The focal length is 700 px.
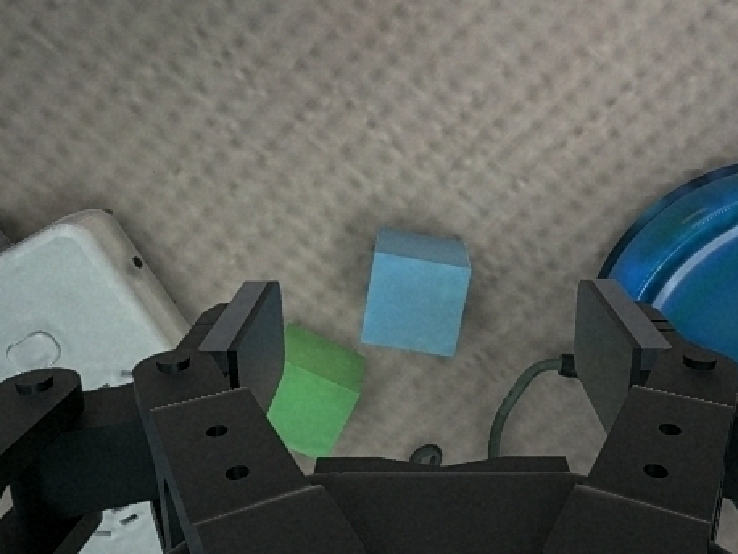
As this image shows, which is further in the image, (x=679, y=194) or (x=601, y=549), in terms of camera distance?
(x=679, y=194)

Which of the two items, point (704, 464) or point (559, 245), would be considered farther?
point (559, 245)

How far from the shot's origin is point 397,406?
308mm

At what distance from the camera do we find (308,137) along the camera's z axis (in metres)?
0.27

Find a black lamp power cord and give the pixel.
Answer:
(495, 445)

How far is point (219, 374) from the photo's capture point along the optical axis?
4.21 inches

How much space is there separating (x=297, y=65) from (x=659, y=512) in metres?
0.23

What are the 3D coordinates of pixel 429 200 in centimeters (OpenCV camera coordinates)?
(2.4, -3.1, 27.6)

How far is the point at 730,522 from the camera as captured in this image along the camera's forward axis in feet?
1.04

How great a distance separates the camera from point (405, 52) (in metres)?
0.26

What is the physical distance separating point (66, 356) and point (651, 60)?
0.812 ft

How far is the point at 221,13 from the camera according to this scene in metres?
0.26

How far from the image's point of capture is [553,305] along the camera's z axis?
28.8 cm

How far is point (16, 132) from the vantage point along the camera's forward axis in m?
0.28

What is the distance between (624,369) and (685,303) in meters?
0.16

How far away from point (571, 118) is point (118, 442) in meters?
0.21

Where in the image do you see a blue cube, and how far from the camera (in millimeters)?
[424,321], 256 millimeters

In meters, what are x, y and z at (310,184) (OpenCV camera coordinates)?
(-0.023, -0.037, 0.277)

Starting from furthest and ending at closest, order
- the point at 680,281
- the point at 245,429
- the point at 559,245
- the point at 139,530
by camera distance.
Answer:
1. the point at 139,530
2. the point at 559,245
3. the point at 680,281
4. the point at 245,429
